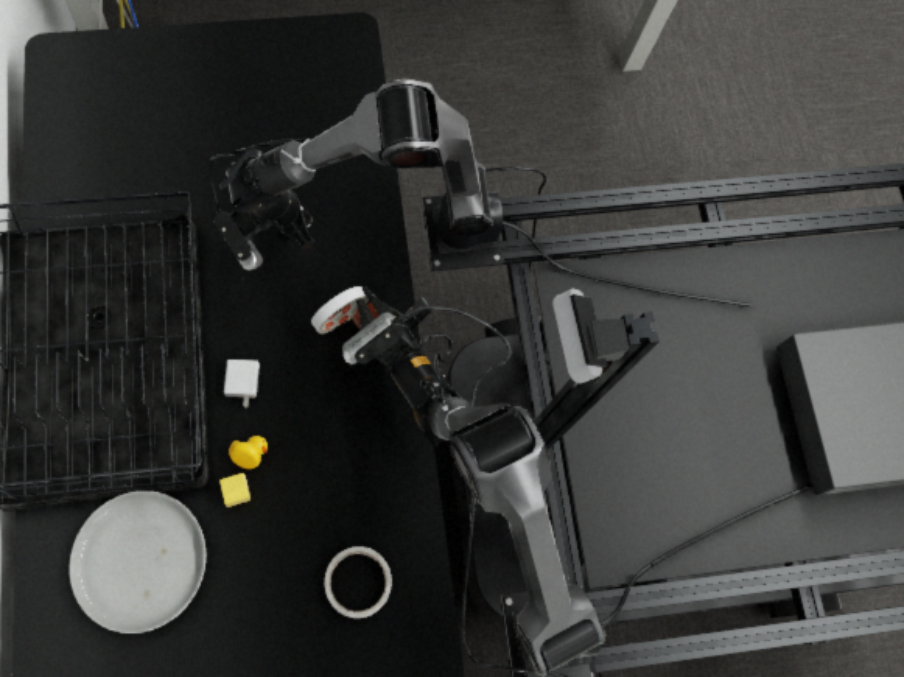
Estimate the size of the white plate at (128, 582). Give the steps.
Real size ≈ 18.6 cm
Edge pixels: (137, 491), (137, 633)
Apparent size = 633 − 491 = 142 px
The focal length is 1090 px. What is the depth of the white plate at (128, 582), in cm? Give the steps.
Depth = focal length × real size / apparent size = 1090 × 18.6 / 142 = 142.8 cm
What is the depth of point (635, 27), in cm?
260.6
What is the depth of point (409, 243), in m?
2.513
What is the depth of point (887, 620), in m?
1.533
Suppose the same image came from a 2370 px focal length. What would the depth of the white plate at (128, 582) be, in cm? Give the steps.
Depth = focal length × real size / apparent size = 2370 × 18.6 / 142 = 310.4 cm
